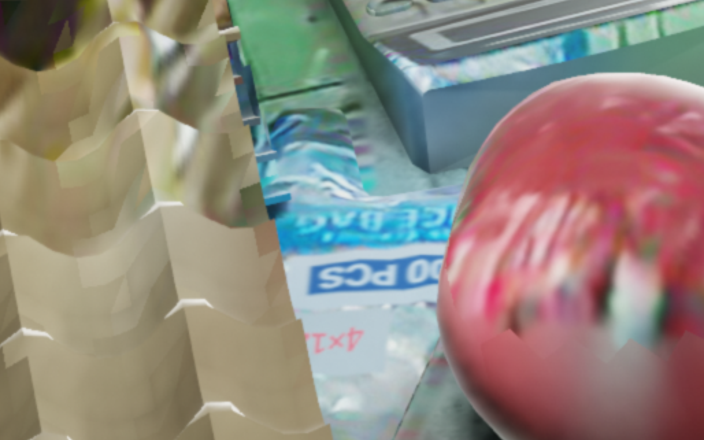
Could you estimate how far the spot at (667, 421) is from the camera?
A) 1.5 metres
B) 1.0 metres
A
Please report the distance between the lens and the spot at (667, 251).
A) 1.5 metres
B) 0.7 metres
A
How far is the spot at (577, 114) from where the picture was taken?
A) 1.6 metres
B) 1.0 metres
A
